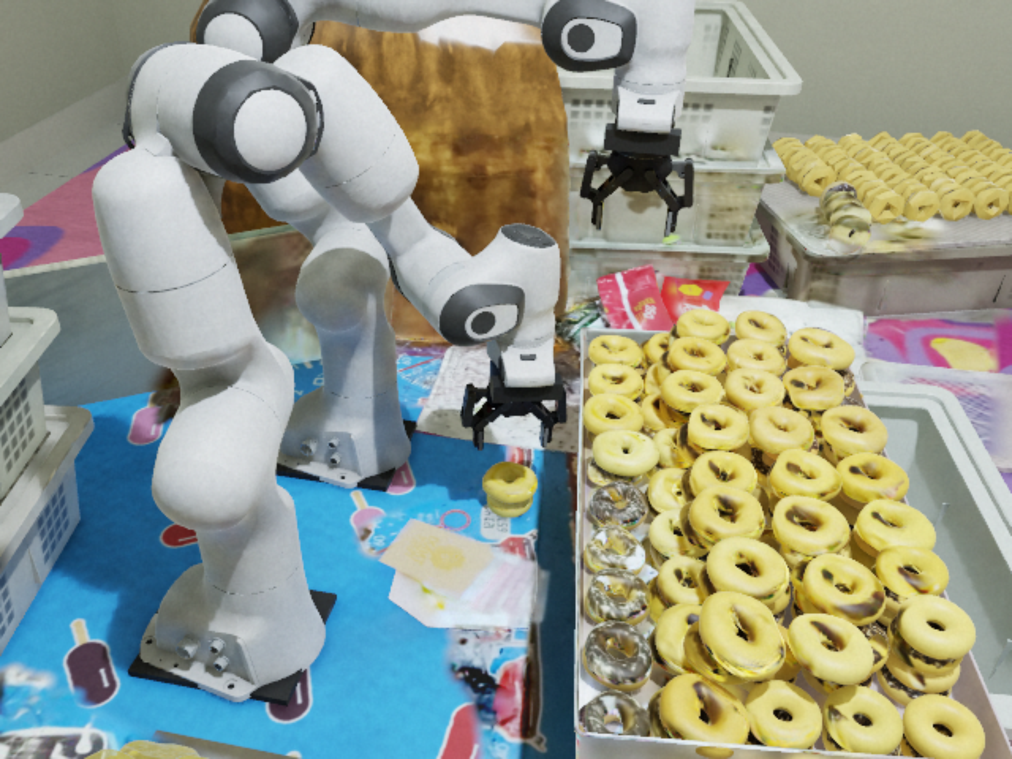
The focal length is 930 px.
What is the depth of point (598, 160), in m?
1.201
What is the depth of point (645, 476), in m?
1.190
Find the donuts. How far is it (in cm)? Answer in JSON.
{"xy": [916, 181], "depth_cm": 186.5}
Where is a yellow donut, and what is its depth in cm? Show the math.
Position in the image: (644, 446)
Endpoints: (593, 453), (659, 453)
Size in pixels = 659 - 593 = 66 px
Actual size: about 8.2 cm
Depth = focal length * actual size / size in pixels = 930 * 8.2 / 66 = 115.5 cm
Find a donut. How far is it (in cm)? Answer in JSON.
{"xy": [952, 718], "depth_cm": 84.9}
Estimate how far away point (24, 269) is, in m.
1.274
